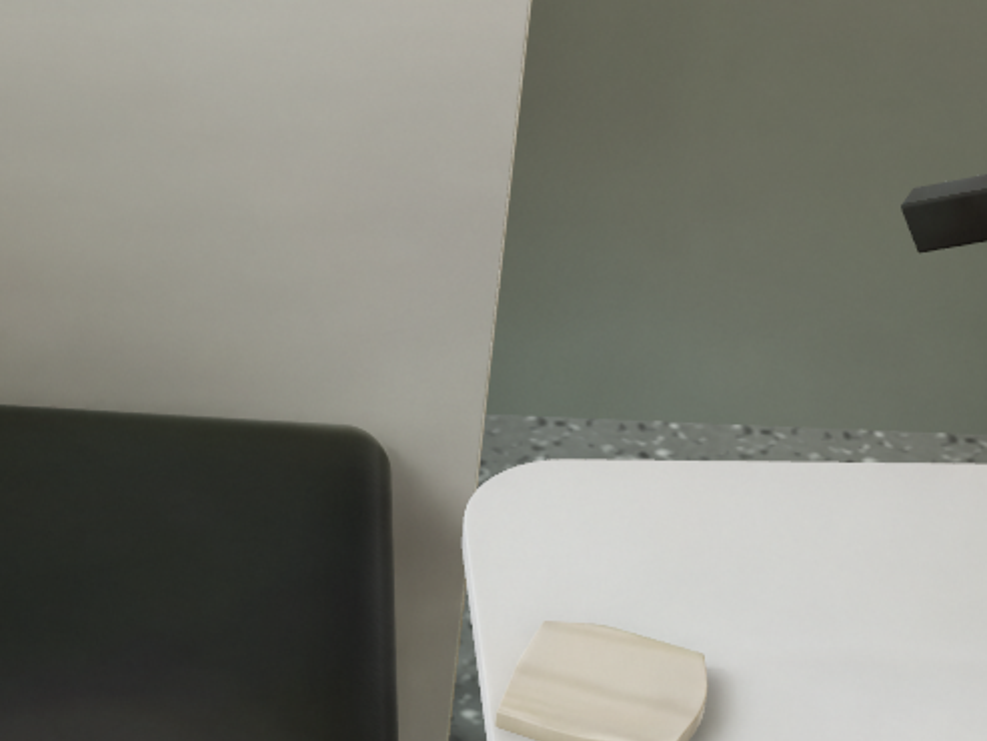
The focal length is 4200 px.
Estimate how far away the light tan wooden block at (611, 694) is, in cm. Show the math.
Physical size ≈ 7.1 cm
Edge pixels: (515, 666), (700, 720)
Size in pixels = √((700 − 515)² + (720 − 666)²) = 193 px
Distance from the camera = focal length × physical size ÷ size in pixels = 4200 × 7.1 ÷ 193 = 154.5 cm
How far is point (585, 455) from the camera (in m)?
2.897
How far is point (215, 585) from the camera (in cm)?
198.9
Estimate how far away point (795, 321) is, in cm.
304.2
